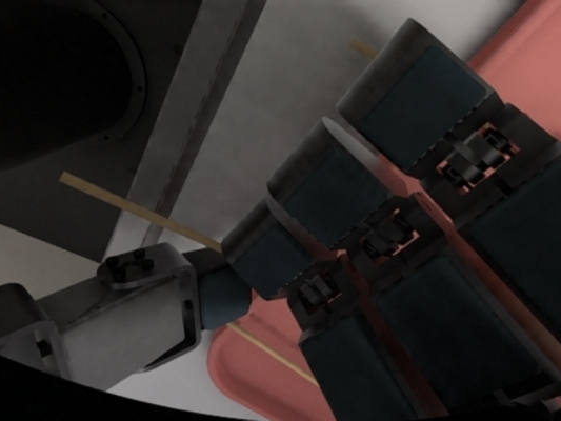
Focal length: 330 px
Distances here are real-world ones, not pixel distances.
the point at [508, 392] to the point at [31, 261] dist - 1264 millimetres
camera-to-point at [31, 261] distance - 1028 millimetres
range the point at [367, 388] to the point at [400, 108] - 72 millimetres
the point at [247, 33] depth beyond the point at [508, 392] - 75 millimetres
